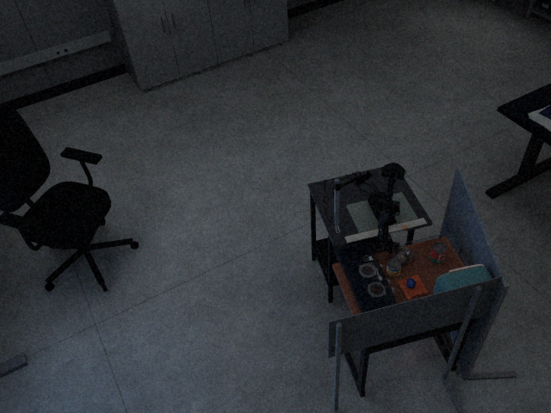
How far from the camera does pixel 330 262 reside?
2863 millimetres

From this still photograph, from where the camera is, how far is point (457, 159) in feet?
12.985

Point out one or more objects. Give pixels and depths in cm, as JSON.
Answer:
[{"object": "tomato can", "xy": [437, 251], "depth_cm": 243.3}, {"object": "black toy stove", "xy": [363, 281], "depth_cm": 238.5}, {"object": "orange towel", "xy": [418, 291], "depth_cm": 237.0}, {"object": "silver pot", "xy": [408, 255], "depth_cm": 251.1}]

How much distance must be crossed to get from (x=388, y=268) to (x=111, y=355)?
1696mm

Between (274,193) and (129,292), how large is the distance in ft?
4.084

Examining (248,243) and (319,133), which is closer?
(248,243)

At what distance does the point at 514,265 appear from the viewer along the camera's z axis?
3.257 m

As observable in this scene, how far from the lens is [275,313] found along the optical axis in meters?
3.133

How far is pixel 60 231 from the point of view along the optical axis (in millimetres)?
3060

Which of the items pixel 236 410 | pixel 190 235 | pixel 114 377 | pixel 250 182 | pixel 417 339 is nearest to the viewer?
pixel 417 339

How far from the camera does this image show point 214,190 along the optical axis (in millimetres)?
3903

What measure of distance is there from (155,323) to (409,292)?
1.578 metres

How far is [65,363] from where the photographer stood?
9.836ft

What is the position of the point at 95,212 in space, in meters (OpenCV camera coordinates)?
(-1.090, 0.039, 3.148)

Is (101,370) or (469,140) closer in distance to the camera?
(101,370)

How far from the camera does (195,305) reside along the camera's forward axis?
10.543 ft

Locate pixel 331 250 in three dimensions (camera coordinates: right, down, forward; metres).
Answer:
(0.303, 0.239, 2.789)

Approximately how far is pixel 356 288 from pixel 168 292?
1415 millimetres
